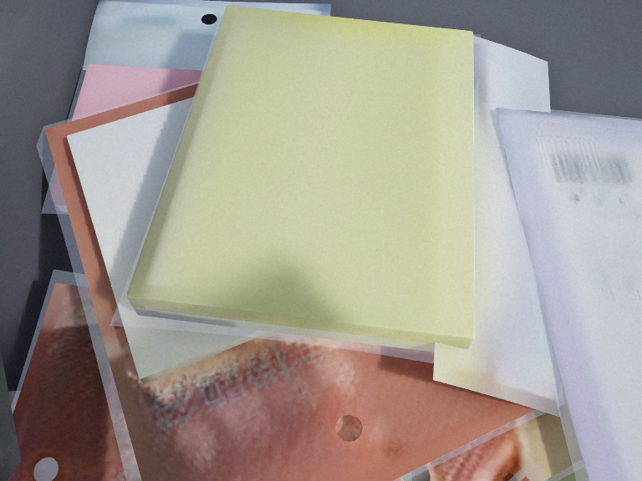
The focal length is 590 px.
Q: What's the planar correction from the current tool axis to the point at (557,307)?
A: Move 5.1 cm right and 2.3 cm down.
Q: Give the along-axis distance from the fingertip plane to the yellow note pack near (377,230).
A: About 5.3 cm.
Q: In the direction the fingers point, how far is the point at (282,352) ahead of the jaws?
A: About 4.2 cm, forward only.
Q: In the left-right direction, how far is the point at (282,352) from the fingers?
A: My estimate is 1.5 cm left.
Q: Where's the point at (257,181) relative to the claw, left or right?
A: The point at (257,181)? left.
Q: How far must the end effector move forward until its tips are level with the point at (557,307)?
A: 4.9 cm forward.
